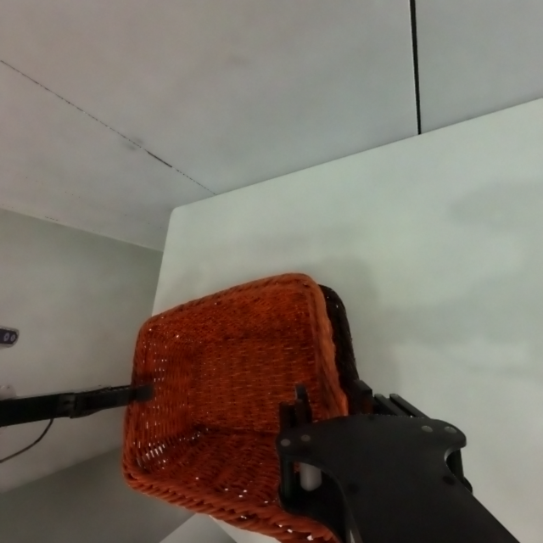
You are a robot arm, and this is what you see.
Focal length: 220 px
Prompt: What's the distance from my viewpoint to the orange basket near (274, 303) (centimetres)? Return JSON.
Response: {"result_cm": 25.9}

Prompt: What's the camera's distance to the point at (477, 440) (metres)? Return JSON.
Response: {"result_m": 0.213}

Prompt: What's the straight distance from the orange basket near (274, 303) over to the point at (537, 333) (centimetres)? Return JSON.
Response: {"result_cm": 24.7}

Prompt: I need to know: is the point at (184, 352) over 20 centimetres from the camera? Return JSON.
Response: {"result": true}

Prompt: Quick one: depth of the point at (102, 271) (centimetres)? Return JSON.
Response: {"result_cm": 112.8}

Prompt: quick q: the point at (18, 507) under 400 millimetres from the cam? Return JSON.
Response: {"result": false}

